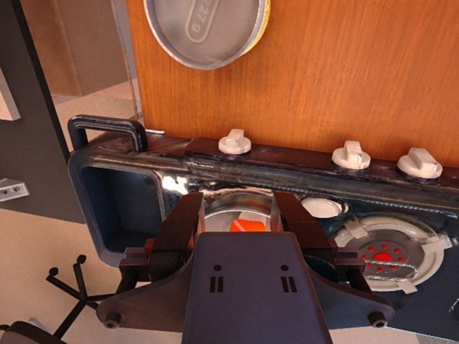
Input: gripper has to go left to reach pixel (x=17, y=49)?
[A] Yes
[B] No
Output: [A]
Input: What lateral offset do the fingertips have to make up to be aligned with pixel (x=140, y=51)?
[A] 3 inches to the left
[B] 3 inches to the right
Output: [A]
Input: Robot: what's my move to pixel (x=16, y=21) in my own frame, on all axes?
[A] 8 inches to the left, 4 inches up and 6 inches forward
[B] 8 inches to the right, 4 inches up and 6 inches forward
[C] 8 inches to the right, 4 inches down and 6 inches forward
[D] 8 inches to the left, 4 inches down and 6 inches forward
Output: [A]
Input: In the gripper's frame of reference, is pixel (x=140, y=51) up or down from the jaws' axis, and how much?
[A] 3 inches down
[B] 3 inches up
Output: [B]
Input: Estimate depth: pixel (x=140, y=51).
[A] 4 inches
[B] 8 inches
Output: [B]
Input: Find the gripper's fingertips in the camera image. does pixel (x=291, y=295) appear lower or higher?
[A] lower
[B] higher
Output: [A]
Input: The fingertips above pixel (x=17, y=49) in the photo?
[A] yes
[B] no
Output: [B]
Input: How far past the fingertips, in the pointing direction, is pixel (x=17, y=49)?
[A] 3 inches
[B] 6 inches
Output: [B]
